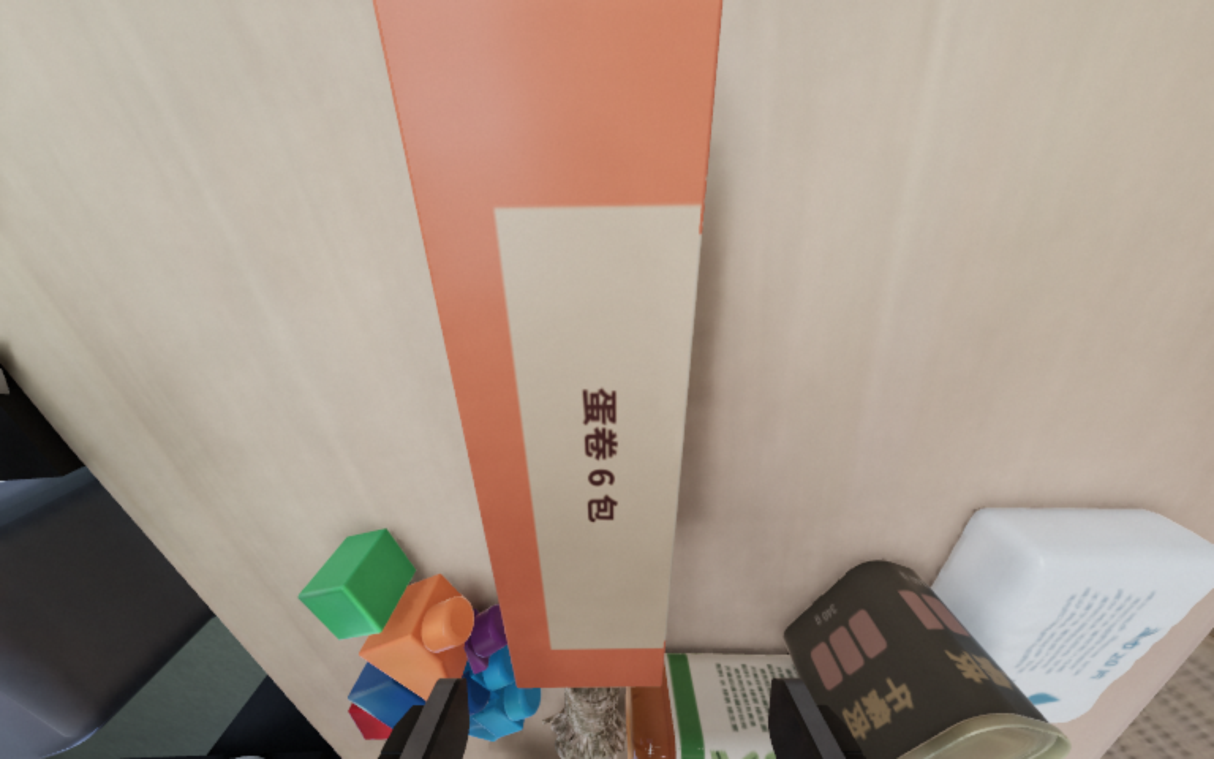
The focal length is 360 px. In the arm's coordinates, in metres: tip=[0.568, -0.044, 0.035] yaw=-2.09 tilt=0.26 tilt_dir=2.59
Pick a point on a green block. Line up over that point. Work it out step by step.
Green block: at (370, 584)
Where the gripper would land: (617, 618)
Error right in the picture ≈ -0.135 m
Error up in the picture ≈ -0.058 m, ignoring height (the point only appears above the landing spot because of the viewpoint)
Picture right, in the arm's axes = (cos(yaw), sin(yaw)) = (cos(-2.09), sin(-2.09)) = (-0.496, -0.868)
Picture up, in the arm's axes = (-sin(yaw), cos(yaw)) = (0.868, -0.496)
Move = error right × picture right + error up × picture up = -0.135 × (-0.496, -0.868) + (-0.058) × (0.868, -0.496) = (0.017, 0.146) m
Goal = tip + move = (0.568, -0.044) + (0.017, 0.146) = (0.585, 0.102) m
Distance to move = √(0.017² + 0.146²) = 0.147 m
Lined up before moving (within 0.02 m)? 0.147 ≥ 0.02, so no
